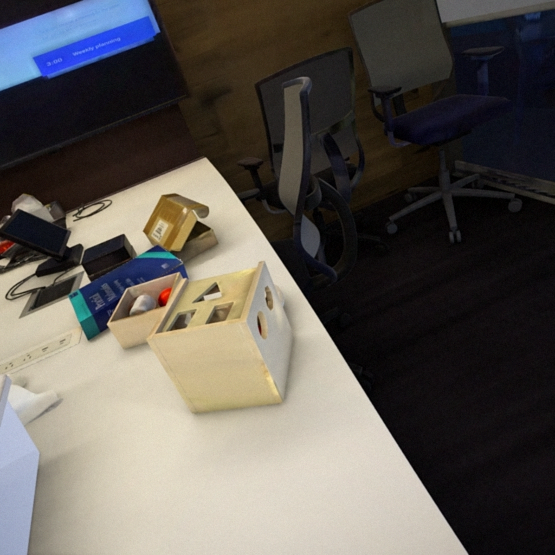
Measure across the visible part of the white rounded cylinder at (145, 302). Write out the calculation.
Real span ≈ 4.3 cm
Opposite edges: (132, 306), (154, 300)
Apparent span = √((154 - 132)² + (306 - 300)²) = 23 px
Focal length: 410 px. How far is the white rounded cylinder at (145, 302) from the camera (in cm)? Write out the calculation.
Depth = focal length · real span / apparent span = 410 · 4.3 / 23 = 76.7 cm
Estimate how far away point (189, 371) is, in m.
0.529
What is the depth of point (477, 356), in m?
1.452
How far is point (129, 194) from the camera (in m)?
1.916
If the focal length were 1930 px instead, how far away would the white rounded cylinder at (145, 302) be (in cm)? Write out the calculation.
Depth = focal length · real span / apparent span = 1930 · 4.3 / 23 = 360.8 cm
